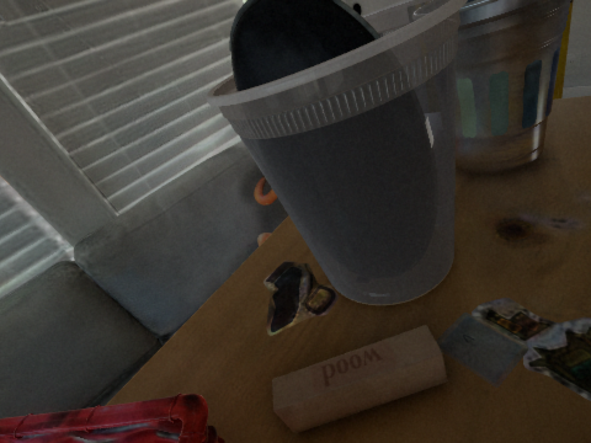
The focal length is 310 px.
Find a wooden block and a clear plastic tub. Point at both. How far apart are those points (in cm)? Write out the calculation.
Wooden block: pixel (408, 373), depth: about 13.1 cm
Clear plastic tub: pixel (395, 154), depth: about 11.9 cm
Gap across the image: about 9.2 cm
Depth gap = 13.1 - 11.9 = 1.2 cm
Straight-line distance = sqrt(gap across the image^2 + depth gap^2) = sqrt(9.2^2 + 1.2^2) = 9.3 cm
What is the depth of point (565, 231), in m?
0.182
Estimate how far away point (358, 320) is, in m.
0.183
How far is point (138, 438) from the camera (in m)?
0.090
